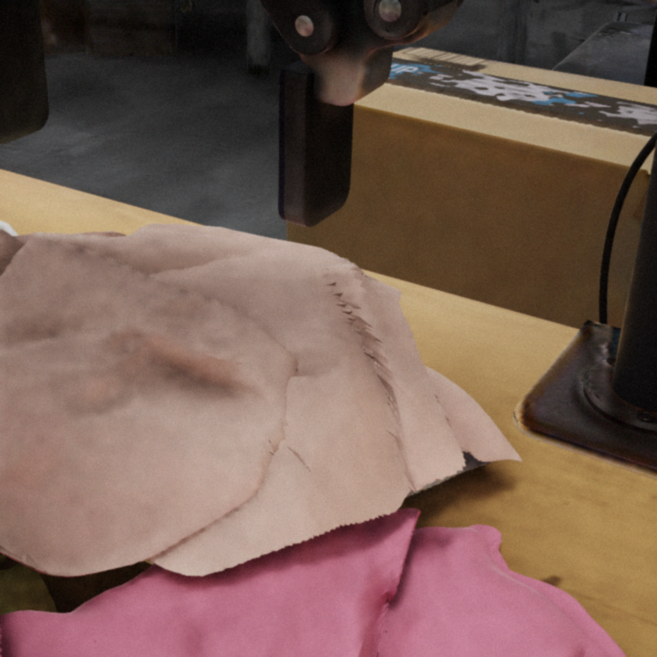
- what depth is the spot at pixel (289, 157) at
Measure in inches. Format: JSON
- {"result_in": 9.4}
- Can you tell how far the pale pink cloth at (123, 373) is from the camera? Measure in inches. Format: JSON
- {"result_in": 10.3}
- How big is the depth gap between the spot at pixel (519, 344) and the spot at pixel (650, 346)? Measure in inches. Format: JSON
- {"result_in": 2.5}
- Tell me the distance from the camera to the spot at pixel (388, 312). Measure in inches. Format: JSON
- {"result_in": 12.4}
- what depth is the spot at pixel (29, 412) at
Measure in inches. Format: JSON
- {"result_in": 9.8}
